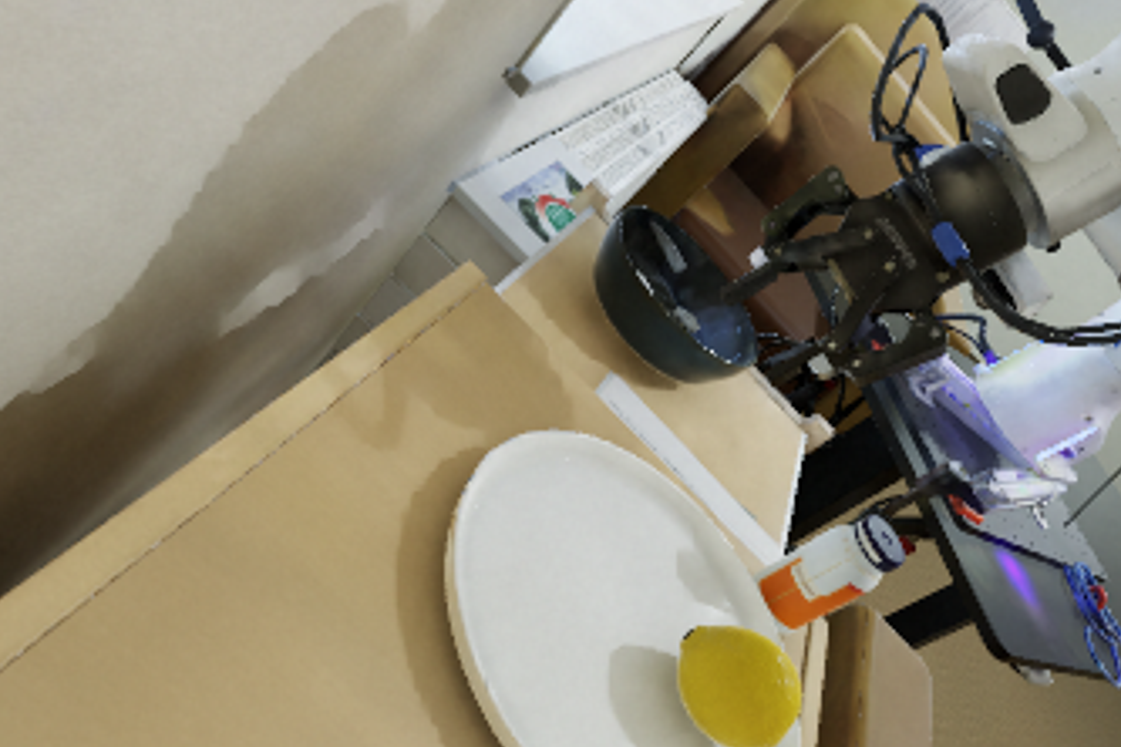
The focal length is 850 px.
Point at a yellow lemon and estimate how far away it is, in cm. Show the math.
Pixel: (738, 694)
Opposite edges: (680, 689), (801, 689)
Size in the image = 801 − 680 = 121 px
True size ≈ 6.5 cm
Depth = focal length × true size ÷ size in the image = 850 × 6.5 ÷ 121 = 45.7 cm
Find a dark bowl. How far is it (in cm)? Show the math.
Pixel: (688, 351)
Opposite edges: (602, 235), (740, 373)
Size in the image = √((740 − 602)² + (373 − 235)²) = 195 px
True size ≈ 17.2 cm
Depth = focal length × true size ÷ size in the image = 850 × 17.2 ÷ 195 = 75.0 cm
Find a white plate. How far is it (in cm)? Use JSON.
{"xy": [584, 526], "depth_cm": 52.3}
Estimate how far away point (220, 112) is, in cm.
39.0
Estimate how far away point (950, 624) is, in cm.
179.3
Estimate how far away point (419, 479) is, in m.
0.460
